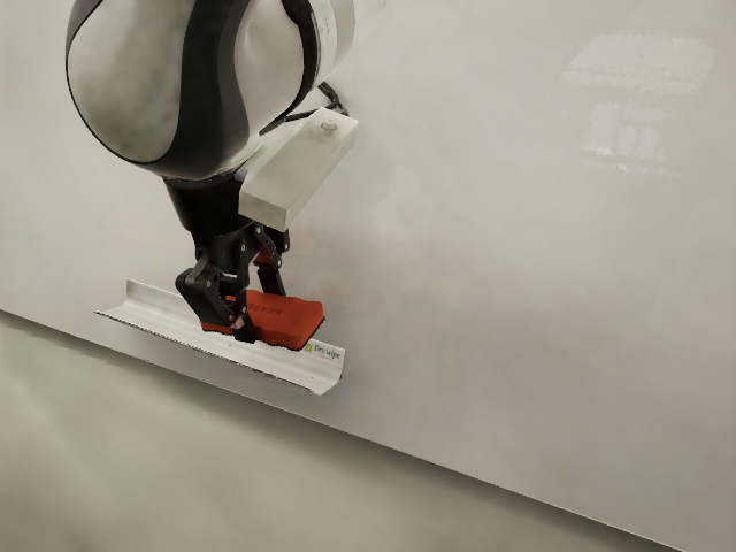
A string stretched from the spot at (169, 309) to the orange eraser @ (296, 323) would measure 24.1 centimeters.
In camera coordinates, the orange eraser @ (296, 323) has a depth of 54.4 centimeters.
In camera coordinates, the spot at (283, 322) has a depth of 54.7 centimeters.
The 3D distance between the spot at (81, 22) and the spot at (565, 523) comes to 57.7 centimeters.
Going straight from the spot at (250, 404) to the spot at (239, 55) covers 52.9 centimeters.
